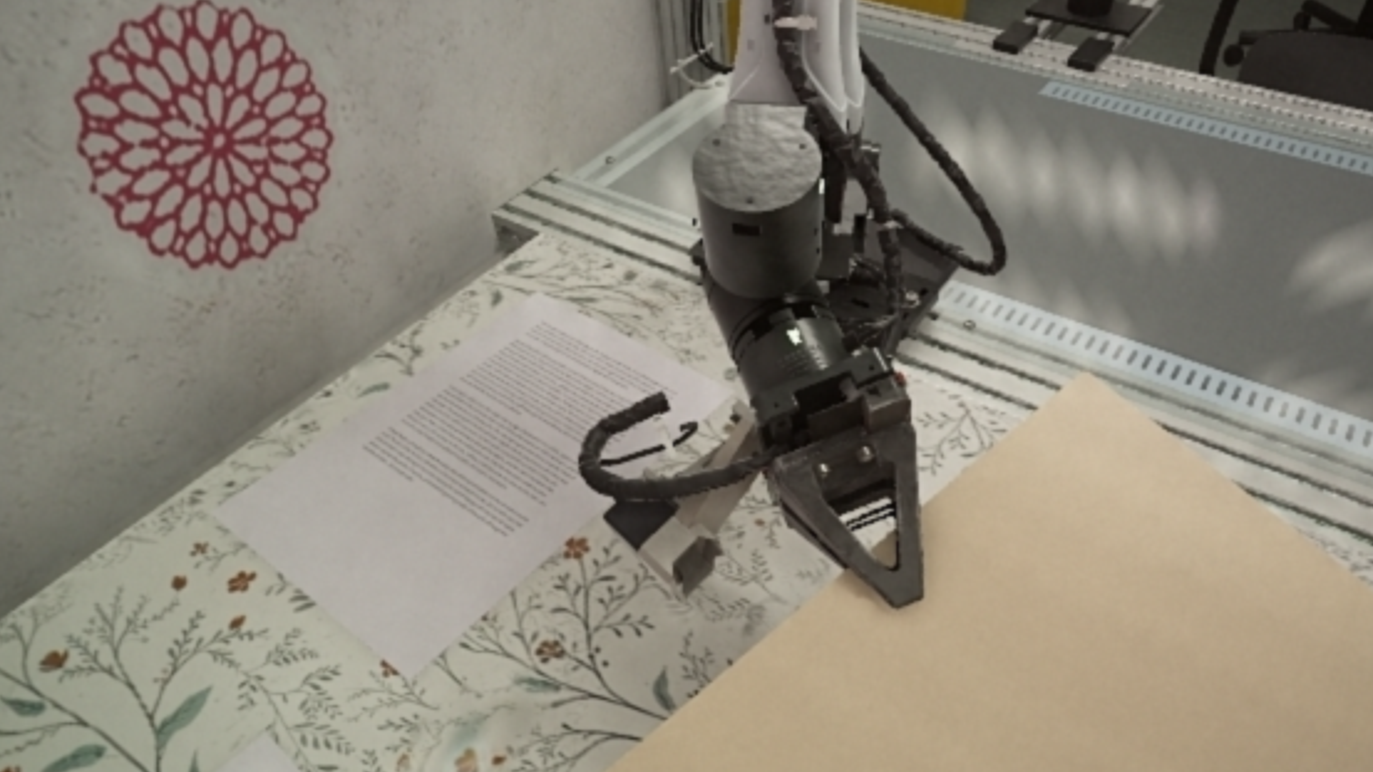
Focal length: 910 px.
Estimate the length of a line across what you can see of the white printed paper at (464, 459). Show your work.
True size ≈ 29.4 cm
Opposite edges: (310, 596), (612, 328)
Size in pixels = sqrt((612 - 310)^2 + (596 - 328)^2) = 404 px
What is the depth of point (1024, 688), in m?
0.375
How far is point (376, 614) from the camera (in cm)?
55.0
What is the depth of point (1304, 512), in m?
0.597
